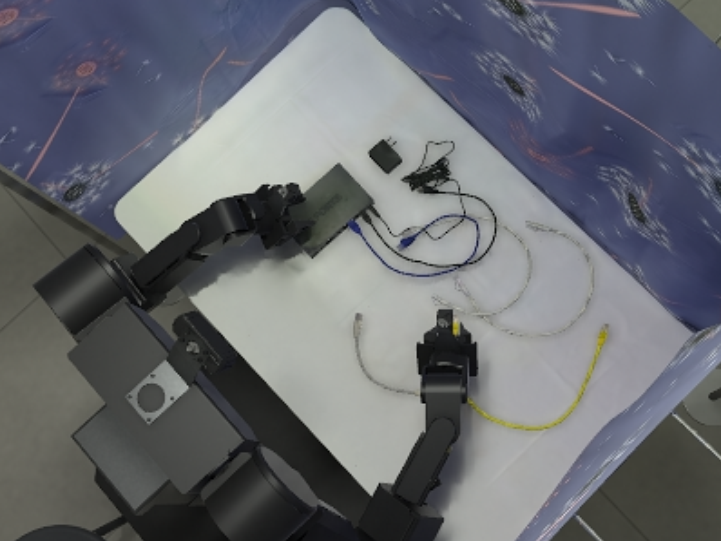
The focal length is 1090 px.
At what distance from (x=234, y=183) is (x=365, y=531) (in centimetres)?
70.6

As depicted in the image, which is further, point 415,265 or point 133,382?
point 415,265

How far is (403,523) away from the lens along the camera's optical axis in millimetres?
1716

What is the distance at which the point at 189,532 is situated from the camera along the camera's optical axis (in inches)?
96.03

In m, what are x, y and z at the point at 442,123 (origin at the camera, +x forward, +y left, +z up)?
(2.028, -0.154, 0.273)

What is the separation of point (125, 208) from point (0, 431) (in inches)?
39.83

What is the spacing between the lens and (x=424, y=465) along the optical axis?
1.728 meters

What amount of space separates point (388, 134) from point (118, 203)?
0.531m

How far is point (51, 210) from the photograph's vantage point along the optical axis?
211.5cm

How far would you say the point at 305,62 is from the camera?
209.0cm

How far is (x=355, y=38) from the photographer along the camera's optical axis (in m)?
2.086

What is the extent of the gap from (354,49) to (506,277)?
0.530m

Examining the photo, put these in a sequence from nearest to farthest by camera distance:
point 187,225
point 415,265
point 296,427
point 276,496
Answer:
point 276,496 < point 187,225 < point 415,265 < point 296,427

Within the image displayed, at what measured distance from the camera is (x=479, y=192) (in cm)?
199.1

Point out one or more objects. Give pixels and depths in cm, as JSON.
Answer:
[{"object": "black power adapter", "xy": [381, 149], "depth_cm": 201.2}]

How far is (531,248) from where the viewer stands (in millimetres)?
1957

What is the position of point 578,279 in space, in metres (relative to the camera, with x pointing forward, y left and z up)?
(1.934, -0.390, -0.016)

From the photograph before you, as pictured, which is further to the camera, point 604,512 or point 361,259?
point 604,512
